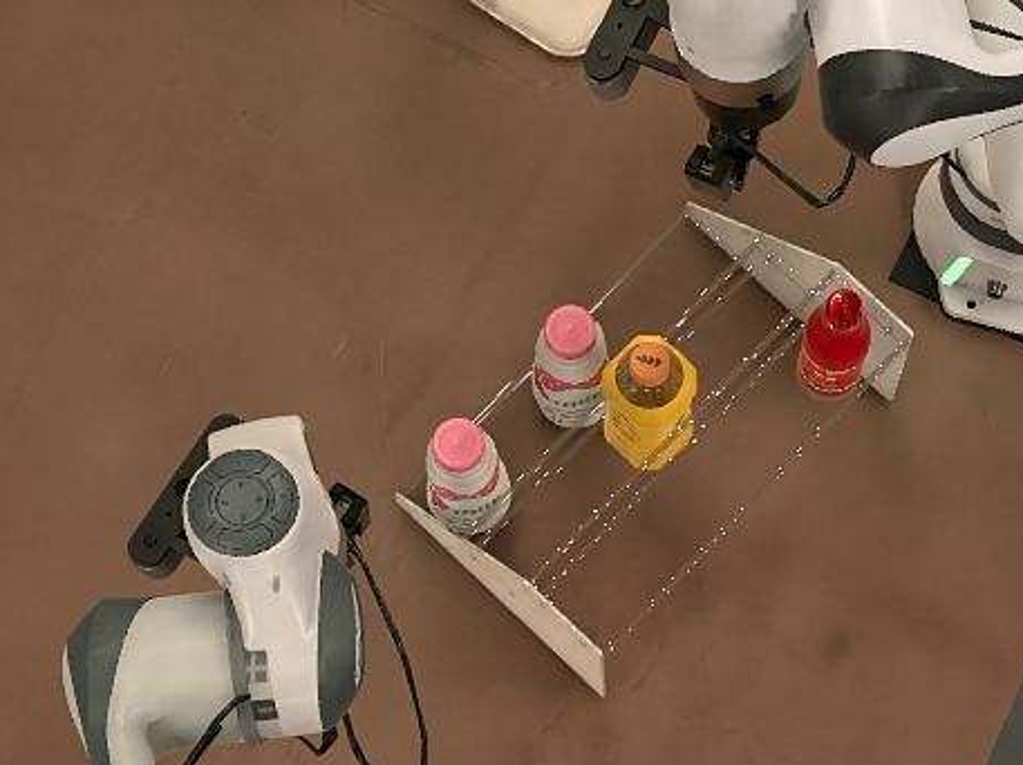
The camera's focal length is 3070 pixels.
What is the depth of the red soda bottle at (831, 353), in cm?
226.7
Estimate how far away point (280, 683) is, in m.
1.877
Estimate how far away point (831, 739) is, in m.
2.496
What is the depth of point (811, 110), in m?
2.613
